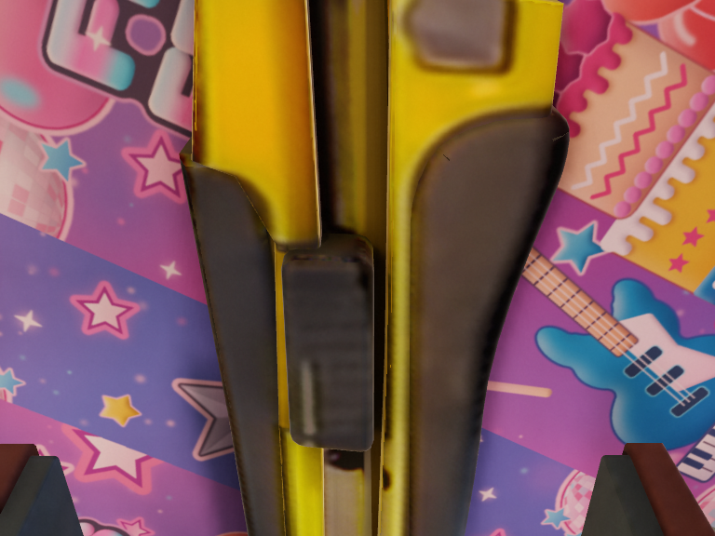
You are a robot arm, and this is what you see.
<question>Is the gripper lined up with the spot at (667, 309) to within 4.3 cm?</question>
<answer>No</answer>
<question>In this image, is the spot at (497, 183) less than 7.3 cm from the tips of the fingers?</question>
<answer>Yes</answer>
<question>from the fingertips, is the spot at (136, 436) under 3 cm away</question>
<answer>No</answer>
<question>How far forward along the tool axis does the spot at (667, 309) sit relative to the gripper's fingertips? I need it in centimetres. Round it.</question>
<answer>3 cm</answer>
